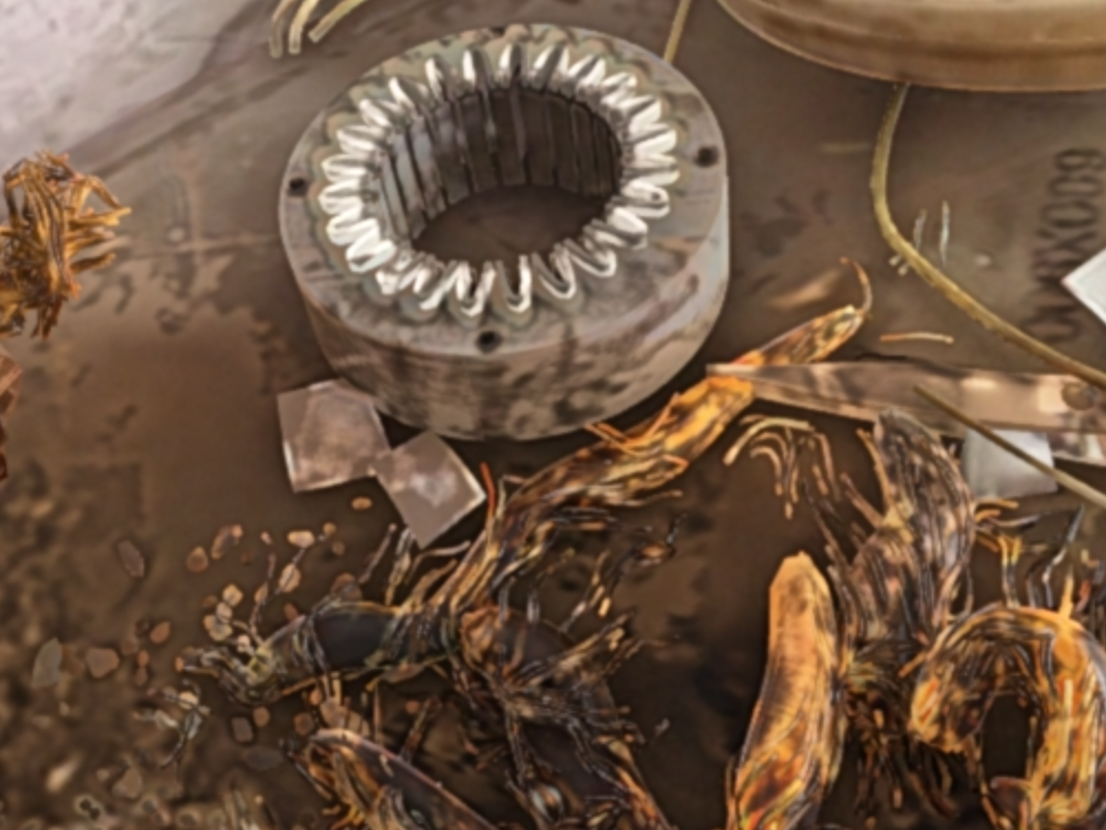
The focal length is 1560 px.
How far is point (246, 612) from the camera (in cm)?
30.8
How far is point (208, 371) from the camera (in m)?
0.346
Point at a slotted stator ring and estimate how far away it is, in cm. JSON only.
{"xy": [601, 316], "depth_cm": 29.6}
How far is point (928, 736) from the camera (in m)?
0.247
